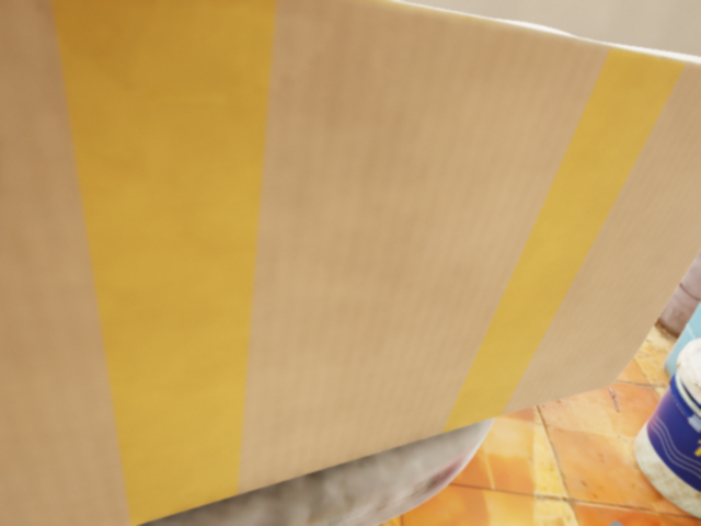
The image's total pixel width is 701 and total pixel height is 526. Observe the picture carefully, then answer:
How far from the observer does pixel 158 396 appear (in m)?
0.162

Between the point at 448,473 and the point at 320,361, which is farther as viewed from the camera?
the point at 448,473

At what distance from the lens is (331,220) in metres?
0.150

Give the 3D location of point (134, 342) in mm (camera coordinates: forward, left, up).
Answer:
(145, 71, -26)

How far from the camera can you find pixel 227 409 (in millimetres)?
181

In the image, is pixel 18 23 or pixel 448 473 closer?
pixel 18 23

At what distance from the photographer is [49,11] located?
9.2 centimetres

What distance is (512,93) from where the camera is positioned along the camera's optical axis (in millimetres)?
152

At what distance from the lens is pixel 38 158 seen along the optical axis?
0.105 m

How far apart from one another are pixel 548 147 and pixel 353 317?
0.103m

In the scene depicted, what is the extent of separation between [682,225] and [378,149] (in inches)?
8.47

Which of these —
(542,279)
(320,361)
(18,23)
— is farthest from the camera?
(542,279)

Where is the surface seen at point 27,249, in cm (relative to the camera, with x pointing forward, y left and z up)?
(11.6, 8.4, 0.4)

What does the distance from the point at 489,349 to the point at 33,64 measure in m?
0.223

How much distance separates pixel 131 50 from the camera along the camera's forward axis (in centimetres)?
10.1

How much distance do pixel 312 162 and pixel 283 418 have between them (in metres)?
0.120

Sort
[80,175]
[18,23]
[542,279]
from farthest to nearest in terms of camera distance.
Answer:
1. [542,279]
2. [80,175]
3. [18,23]

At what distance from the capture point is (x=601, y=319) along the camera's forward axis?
0.276 metres

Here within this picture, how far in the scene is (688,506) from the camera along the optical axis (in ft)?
3.228

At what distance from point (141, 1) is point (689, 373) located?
1160mm

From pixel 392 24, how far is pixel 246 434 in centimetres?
16.9

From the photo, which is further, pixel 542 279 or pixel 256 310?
pixel 542 279

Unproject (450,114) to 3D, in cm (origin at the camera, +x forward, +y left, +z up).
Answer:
(14.7, -3.3, 4.9)
